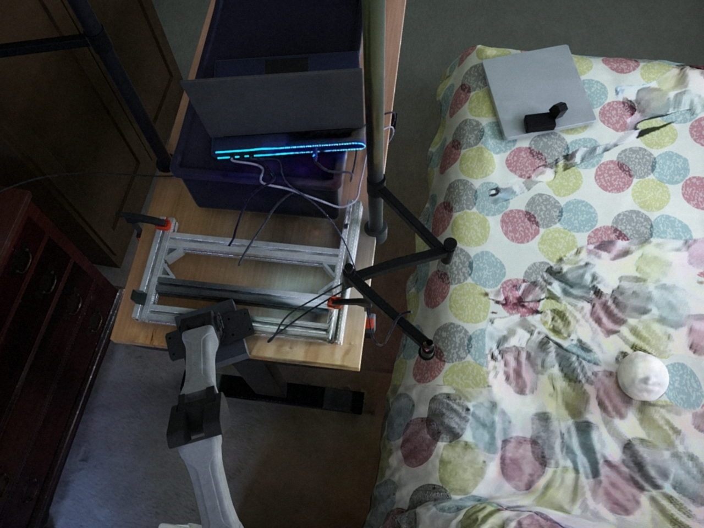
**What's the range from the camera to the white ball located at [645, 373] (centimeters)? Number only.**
154

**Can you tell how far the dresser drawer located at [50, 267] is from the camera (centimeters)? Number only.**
173

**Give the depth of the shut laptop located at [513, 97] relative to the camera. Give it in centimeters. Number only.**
202

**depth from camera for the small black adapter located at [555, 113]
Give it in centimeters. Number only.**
192

